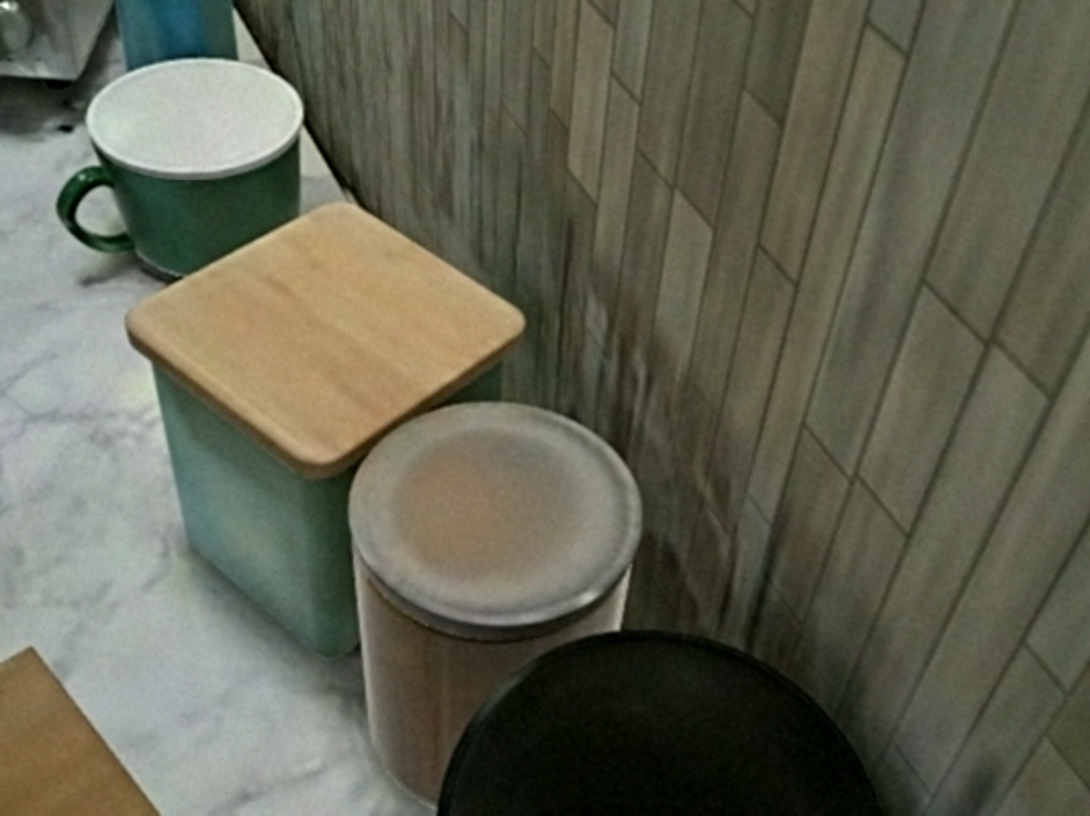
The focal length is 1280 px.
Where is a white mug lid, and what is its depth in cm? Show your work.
Location: (189, 99)
Edge pixels: (85, 119), (302, 119)
Span in pixels = 302 − 85 = 217 px
Actual span ≈ 11.3 cm
Depth = focal length × actual span / span in pixels = 1280 × 11.3 / 217 = 66.7 cm
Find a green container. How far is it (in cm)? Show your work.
Location: (162, 217)
Edge pixels: (57, 214), (300, 202)
Span in pixels = √((300 − 57)² + (214 − 202)²) = 243 px
Actual span ≈ 12.7 cm
Depth = focal length × actual span / span in pixels = 1280 × 12.7 / 243 = 66.9 cm
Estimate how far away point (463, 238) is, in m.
0.65
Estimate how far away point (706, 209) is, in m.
0.42
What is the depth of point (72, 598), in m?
0.58
